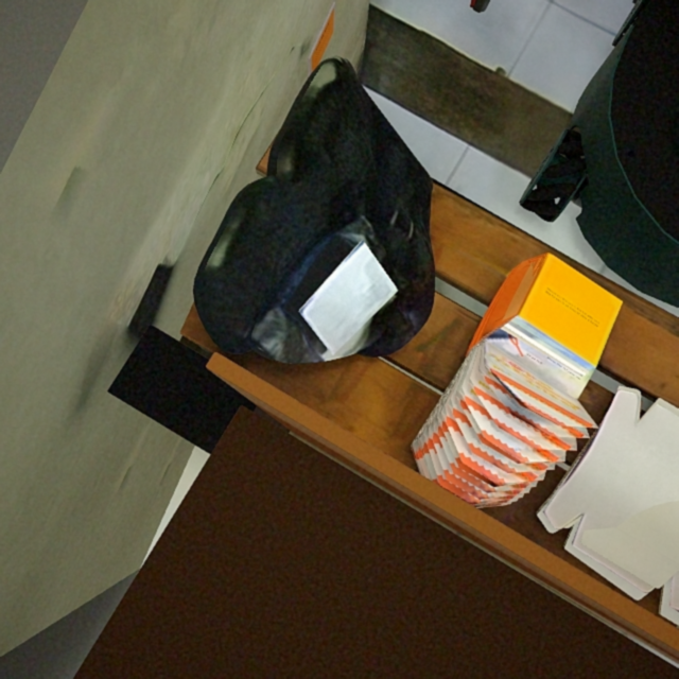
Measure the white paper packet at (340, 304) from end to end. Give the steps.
Real size ≈ 9.4 cm
Opposite edges: (314, 331), (380, 264)
Size in the image = √((380 - 314)² + (331 - 264)²) = 94 px
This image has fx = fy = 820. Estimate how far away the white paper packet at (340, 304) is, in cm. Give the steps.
Depth = focal length · real size / size in the image = 820 · 9.4 / 94 = 82.0 cm
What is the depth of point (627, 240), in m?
1.19
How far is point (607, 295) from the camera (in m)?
0.81
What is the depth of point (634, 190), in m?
1.09
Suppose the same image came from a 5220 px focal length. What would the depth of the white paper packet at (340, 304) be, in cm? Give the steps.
Depth = focal length · real size / size in the image = 5220 · 9.4 / 94 = 522.0 cm
